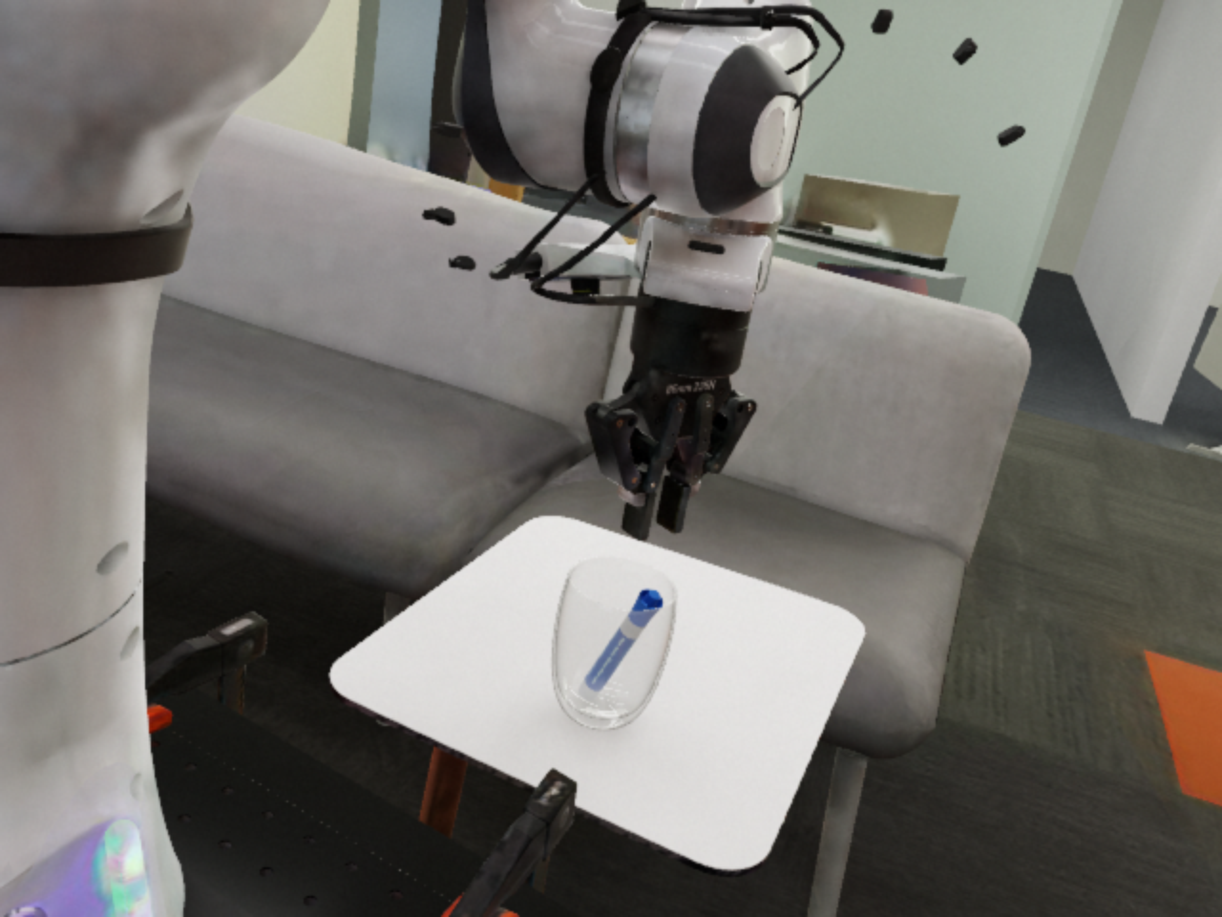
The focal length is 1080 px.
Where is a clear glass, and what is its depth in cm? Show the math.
Position in the image: (625, 661)
Edges: (593, 729), (627, 558)
Span in the image = sqrt((627 - 593)**2 + (729 - 558)**2) = 174 px
Physical span ~ 13.0 cm
Depth = focal length * physical span / span in the image = 1080 * 13.0 / 174 = 80.7 cm
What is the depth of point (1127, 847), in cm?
181.4
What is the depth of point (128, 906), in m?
0.323
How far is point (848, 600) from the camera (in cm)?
147.5
